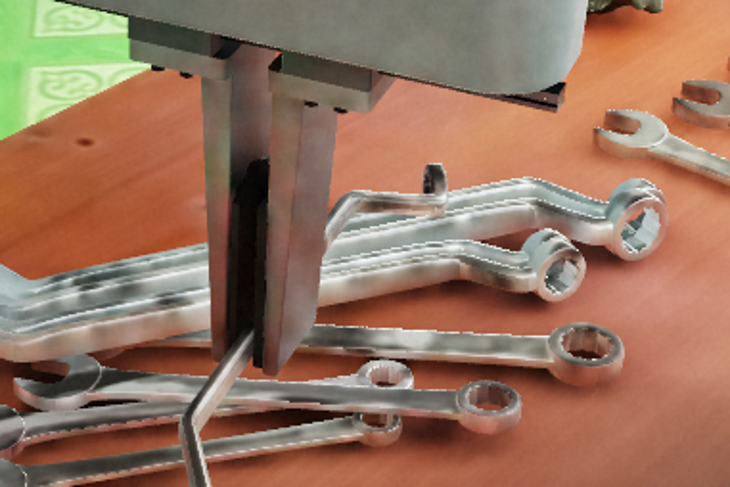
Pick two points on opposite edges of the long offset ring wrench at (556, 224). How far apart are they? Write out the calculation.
True span ≈ 10.0 cm
Edge pixels: (381, 225), (668, 224)
Span in pixels = √((668 − 381)² + (225 − 224)²) = 287 px
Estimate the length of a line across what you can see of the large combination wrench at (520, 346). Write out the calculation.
True span ≈ 8.8 cm
Edge pixels: (344, 325), (622, 359)
Span in pixels = √((622 − 344)² + (359 − 325)²) = 280 px
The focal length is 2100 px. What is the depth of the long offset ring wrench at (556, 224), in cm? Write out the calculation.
Depth = focal length × true span / span in pixels = 2100 × 10.0 / 287 = 73.2 cm
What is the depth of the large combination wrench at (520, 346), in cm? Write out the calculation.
Depth = focal length × true span / span in pixels = 2100 × 8.8 / 280 = 66.0 cm
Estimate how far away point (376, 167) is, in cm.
76.2
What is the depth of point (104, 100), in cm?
78.8
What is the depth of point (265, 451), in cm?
61.2
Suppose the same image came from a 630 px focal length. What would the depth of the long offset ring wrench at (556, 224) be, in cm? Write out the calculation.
Depth = focal length × true span / span in pixels = 630 × 10.0 / 287 = 22.0 cm
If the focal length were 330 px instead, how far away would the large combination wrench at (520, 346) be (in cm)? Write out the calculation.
Depth = focal length × true span / span in pixels = 330 × 8.8 / 280 = 10.4 cm
